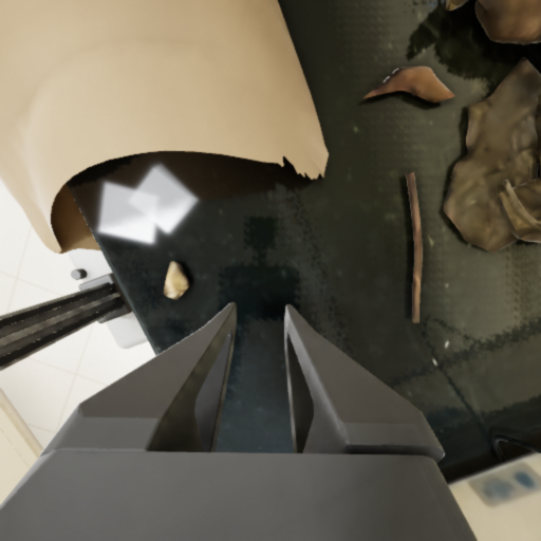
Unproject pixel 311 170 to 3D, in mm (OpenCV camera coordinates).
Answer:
(24, -60, 123)

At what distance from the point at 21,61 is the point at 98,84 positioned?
1.37 inches

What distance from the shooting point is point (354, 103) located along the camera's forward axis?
0.129 m

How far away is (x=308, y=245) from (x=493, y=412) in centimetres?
21.4

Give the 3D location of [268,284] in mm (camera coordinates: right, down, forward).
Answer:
(-1, 10, 147)

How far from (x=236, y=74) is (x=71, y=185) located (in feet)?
0.400

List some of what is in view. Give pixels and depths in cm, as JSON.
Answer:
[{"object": "leaf scrap", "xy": [173, 285], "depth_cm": 13.8}, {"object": "long brown stalk", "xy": [418, 248], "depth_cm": 14.1}, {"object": "curled brown leaf", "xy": [422, 85], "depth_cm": 12.3}, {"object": "dried leaf", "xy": [477, 198], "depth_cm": 13.5}]

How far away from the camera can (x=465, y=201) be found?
0.137 metres

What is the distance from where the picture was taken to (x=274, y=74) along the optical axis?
4.10 inches

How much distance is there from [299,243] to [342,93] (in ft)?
0.314

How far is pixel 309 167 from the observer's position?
122 millimetres

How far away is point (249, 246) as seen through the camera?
14.1 cm

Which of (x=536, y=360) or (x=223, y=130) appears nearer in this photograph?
(x=223, y=130)

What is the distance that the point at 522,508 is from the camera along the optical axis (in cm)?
13.9

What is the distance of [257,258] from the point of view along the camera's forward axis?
14.3 centimetres

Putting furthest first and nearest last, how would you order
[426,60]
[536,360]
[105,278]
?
[105,278], [536,360], [426,60]

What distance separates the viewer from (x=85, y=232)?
137 millimetres
